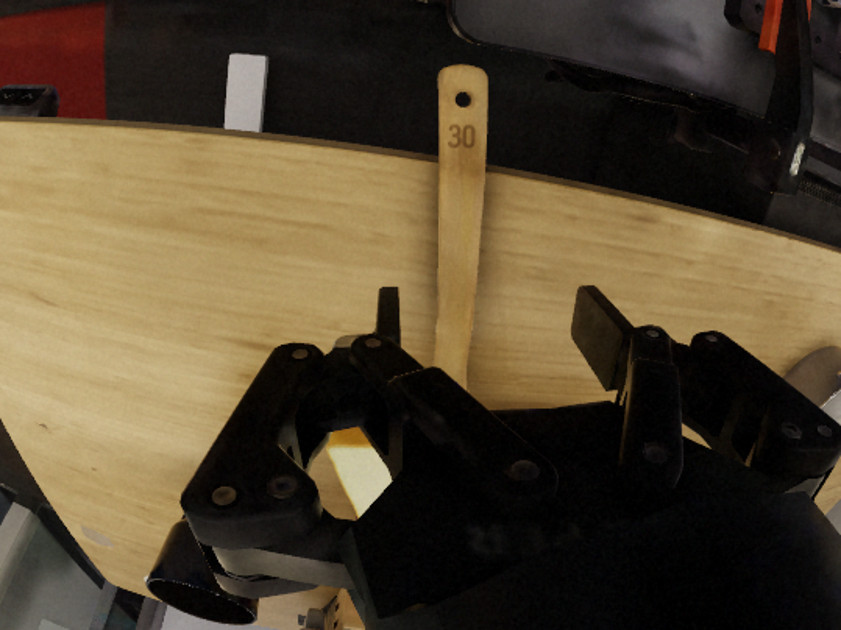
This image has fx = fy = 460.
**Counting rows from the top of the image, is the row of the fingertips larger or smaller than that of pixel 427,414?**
Smaller.

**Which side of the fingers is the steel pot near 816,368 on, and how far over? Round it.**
Right 32cm.

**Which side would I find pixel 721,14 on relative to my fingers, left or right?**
Right.

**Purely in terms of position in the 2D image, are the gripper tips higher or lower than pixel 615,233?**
Lower.

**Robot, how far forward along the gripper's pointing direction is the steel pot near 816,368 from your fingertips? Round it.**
7cm.

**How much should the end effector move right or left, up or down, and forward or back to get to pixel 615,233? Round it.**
Right 9cm, up 0cm and forward 8cm.

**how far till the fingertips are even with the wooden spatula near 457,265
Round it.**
7cm.

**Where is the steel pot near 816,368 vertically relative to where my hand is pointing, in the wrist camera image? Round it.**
Down 11cm.

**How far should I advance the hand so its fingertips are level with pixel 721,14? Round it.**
5cm.

